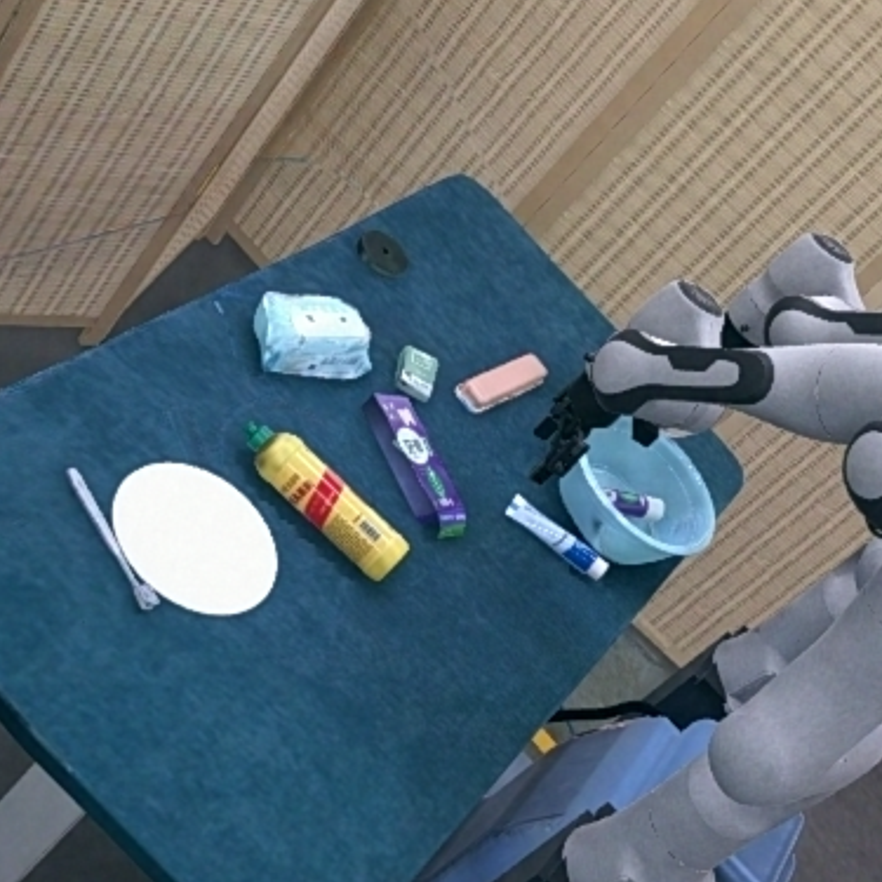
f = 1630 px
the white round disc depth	1.8 meters
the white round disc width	0.2 meters
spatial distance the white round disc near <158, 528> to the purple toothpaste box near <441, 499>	0.4 meters
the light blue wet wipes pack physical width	0.1 meters
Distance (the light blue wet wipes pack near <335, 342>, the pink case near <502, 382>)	0.3 meters
